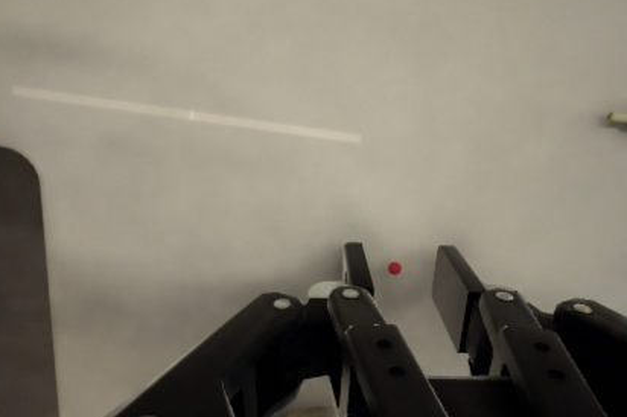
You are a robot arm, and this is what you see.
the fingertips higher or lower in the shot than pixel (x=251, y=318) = higher
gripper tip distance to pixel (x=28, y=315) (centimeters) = 32
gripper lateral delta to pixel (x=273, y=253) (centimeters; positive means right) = -5
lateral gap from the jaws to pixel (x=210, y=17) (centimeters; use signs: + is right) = -6
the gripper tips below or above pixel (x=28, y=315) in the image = above
